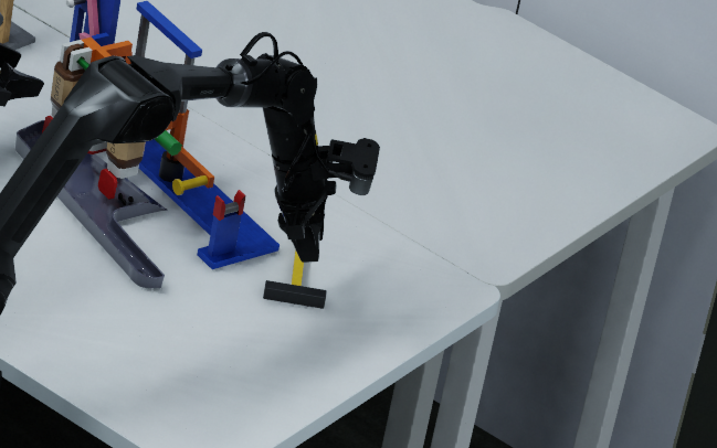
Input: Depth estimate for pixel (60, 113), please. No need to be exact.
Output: 4.1 m
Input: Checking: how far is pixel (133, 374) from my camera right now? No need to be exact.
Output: 4.4 m
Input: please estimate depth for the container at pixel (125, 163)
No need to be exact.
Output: 4.6 m
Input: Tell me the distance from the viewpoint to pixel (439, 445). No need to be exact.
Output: 4.9 m
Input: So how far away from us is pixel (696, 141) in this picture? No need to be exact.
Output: 5.0 m
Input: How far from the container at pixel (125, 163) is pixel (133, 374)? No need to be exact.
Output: 0.3 m
